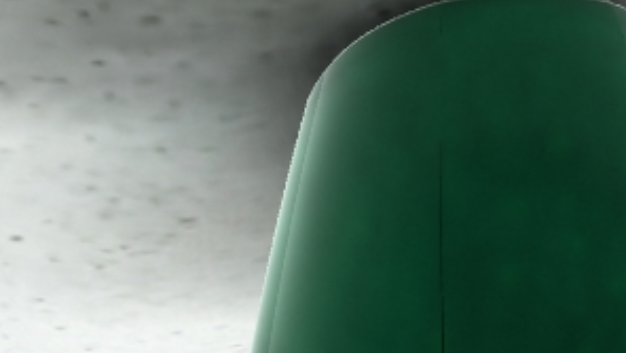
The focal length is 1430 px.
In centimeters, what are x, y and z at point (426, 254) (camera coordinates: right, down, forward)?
(1.1, 0.8, 14.5)

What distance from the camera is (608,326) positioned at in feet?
0.449

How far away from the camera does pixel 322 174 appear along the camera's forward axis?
163 mm

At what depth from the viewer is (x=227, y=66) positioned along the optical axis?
0.595 ft

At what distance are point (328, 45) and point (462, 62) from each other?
0.079 ft

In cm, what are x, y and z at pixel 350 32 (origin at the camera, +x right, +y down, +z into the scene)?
(0.4, -1.7, 17.5)

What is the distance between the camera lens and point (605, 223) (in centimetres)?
14.4

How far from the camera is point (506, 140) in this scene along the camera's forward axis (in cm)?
15.1

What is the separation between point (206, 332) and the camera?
0.264 metres

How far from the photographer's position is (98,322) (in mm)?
259

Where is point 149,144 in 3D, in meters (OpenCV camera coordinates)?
(-0.023, -0.004, 0.199)

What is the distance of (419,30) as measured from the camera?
164 millimetres

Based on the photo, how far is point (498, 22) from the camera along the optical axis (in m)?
0.162
